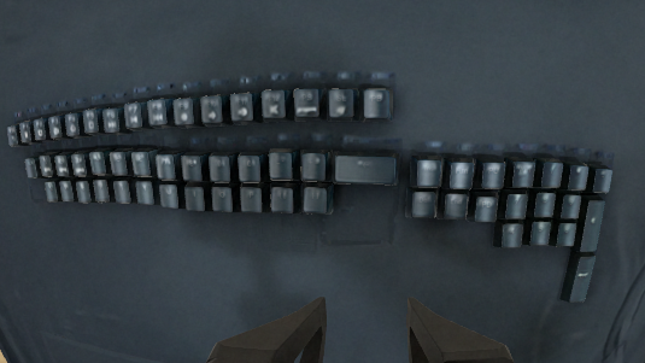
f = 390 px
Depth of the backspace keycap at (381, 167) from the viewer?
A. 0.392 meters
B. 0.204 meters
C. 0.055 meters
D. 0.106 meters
B. 0.204 meters
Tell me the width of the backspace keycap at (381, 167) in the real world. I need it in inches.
0.7 inches
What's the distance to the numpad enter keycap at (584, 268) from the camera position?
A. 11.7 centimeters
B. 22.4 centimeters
B. 22.4 centimeters
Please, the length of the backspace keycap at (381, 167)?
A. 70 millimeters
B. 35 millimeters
B. 35 millimeters
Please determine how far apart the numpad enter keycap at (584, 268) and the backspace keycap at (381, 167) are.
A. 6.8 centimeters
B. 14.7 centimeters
B. 14.7 centimeters
